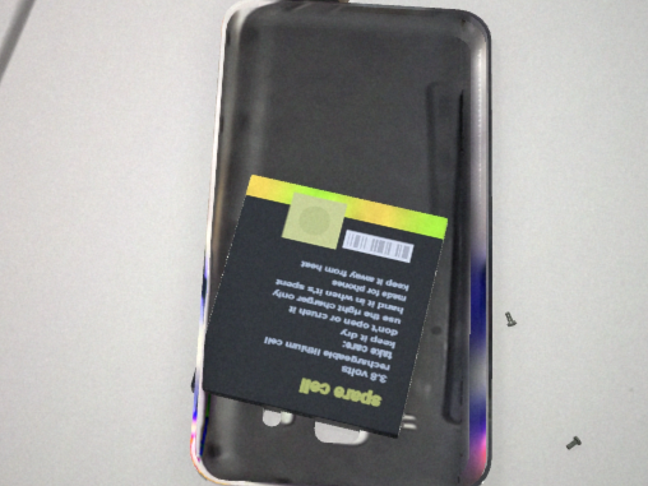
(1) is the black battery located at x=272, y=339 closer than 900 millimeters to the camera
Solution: Yes
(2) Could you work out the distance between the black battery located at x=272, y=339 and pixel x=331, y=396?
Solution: 20 millimeters
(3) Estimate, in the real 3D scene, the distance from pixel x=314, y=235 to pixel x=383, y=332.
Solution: 31 millimeters
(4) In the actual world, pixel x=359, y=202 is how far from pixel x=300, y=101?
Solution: 35 millimeters
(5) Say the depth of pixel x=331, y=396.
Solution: 394 millimeters
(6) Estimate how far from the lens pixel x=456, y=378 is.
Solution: 399 millimeters
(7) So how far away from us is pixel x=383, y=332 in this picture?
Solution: 400 millimeters
